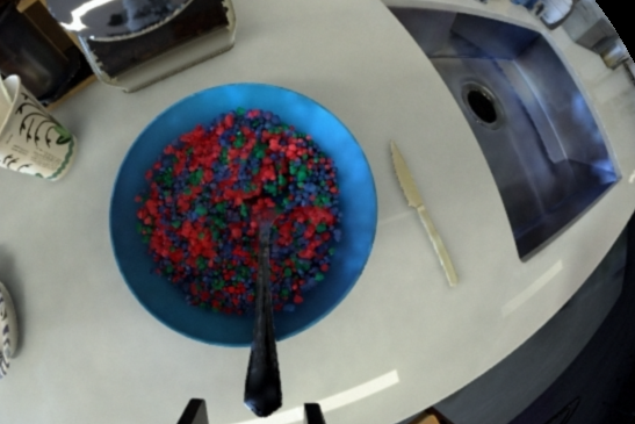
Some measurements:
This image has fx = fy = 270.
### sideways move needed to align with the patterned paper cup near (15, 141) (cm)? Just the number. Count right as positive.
-21.9

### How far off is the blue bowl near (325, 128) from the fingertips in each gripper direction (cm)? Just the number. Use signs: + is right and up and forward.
[+4.1, +15.4, +7.3]

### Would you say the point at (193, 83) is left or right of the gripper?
left

